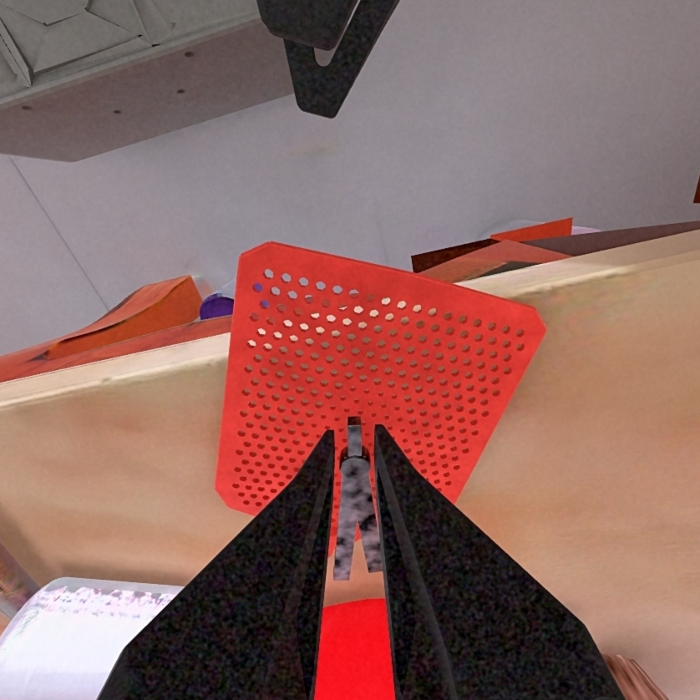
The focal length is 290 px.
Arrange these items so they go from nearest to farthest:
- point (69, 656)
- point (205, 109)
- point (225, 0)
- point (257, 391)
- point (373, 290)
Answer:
point (373, 290), point (257, 391), point (69, 656), point (225, 0), point (205, 109)

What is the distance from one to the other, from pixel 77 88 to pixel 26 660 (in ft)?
1.43

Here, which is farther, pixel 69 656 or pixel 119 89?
pixel 119 89

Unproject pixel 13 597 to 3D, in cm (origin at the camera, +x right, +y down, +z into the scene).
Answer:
(-19.8, 14.5, 19.7)

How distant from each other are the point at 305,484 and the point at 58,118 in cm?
48.5

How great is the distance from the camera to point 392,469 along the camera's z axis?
0.08m

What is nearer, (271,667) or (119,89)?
(271,667)

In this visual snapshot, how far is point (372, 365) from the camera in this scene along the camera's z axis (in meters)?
0.13

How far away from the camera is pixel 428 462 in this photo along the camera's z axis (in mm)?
160

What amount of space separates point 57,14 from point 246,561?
441 millimetres

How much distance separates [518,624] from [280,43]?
0.43 metres

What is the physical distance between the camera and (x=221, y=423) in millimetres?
148

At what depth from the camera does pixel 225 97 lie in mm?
363

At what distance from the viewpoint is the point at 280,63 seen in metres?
0.31

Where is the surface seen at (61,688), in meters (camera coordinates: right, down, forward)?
(-0.153, 0.180, 0.180)

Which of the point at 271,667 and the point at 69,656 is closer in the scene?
the point at 271,667

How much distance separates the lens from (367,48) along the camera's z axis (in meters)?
0.10

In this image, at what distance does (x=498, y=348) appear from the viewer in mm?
126

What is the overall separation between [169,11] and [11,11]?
0.434 feet

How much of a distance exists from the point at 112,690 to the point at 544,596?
5.5cm

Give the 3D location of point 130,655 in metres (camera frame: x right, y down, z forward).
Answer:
(-0.027, 0.037, 0.040)

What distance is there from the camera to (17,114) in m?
0.29

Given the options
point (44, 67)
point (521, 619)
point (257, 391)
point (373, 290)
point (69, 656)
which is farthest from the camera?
point (44, 67)
